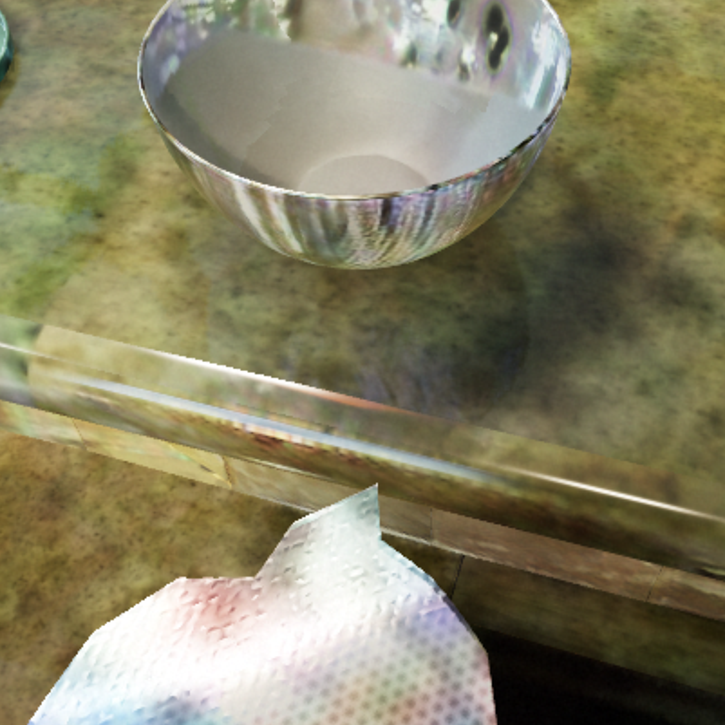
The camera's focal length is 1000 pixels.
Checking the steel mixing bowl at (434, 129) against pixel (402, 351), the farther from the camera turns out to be the steel mixing bowl at (434, 129).
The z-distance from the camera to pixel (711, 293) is 12 inches.
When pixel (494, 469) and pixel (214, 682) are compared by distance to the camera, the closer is pixel (214, 682).
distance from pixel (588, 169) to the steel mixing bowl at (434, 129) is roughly 2 inches
